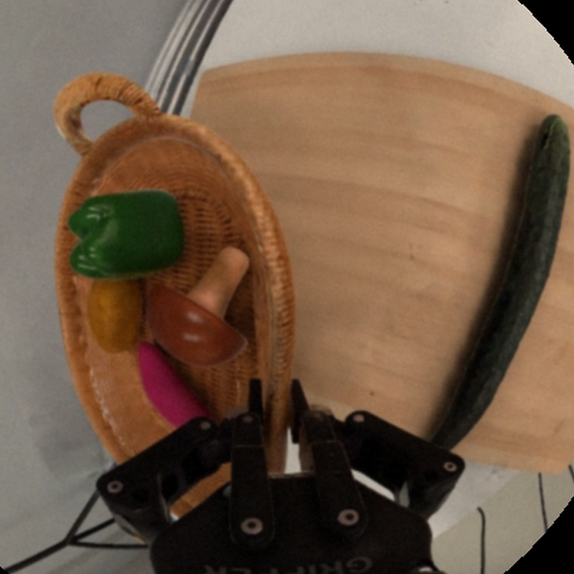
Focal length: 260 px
depth to the yellow brown potato near (x=115, y=317) (mm) = 199
nearest to cam (the brown mushroom near (x=202, y=335)|the magenta sweet potato near (x=161, y=380)) = brown mushroom
the spot at pixel (x=130, y=90) z-depth (mm) = 99
closer: the spot at pixel (x=349, y=69) or the dark green cucumber near (x=498, y=347) = dark green cucumber near (x=498, y=347)
the spot at pixel (x=245, y=455) observed depth (mm) = 78
